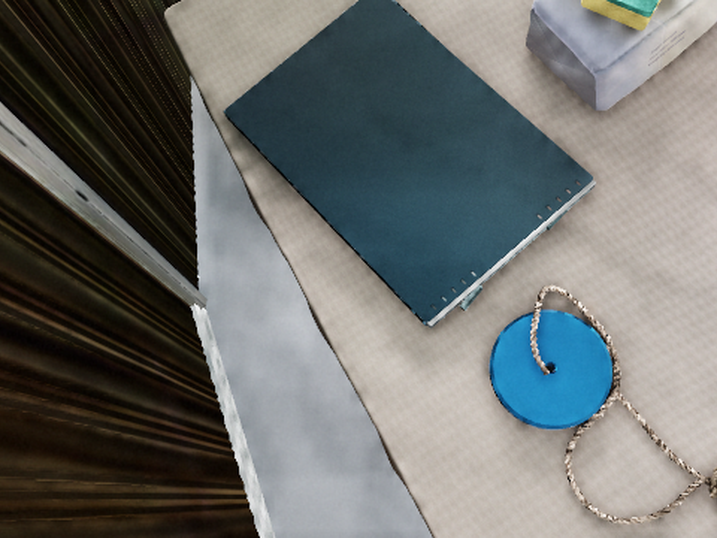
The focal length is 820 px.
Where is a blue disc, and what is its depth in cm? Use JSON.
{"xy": [510, 372], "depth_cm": 71.8}
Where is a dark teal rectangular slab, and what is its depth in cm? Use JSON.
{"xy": [450, 165], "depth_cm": 77.7}
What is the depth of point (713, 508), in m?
0.683
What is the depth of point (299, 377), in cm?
142.9
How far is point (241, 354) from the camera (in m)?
1.451
